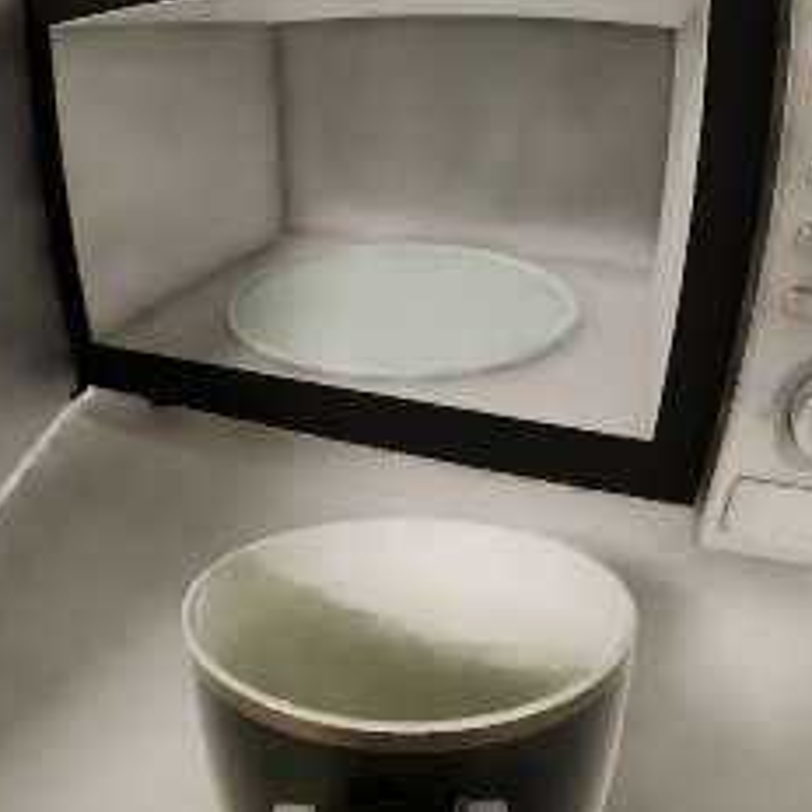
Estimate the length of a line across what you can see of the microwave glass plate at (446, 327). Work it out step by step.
Physical span ≈ 20.4 cm
Edges: (228, 309), (580, 309)
Apparent span = 580 − 228 = 352 px
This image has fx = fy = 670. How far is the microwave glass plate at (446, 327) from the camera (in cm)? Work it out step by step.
Depth = focal length × physical span / apparent span = 670 × 20.4 / 352 = 38.8 cm
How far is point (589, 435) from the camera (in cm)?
27.3
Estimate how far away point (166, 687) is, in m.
0.212
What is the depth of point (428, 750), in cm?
8.4
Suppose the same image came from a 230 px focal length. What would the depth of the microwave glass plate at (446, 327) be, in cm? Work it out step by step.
Depth = focal length × physical span / apparent span = 230 × 20.4 / 352 = 13.3 cm
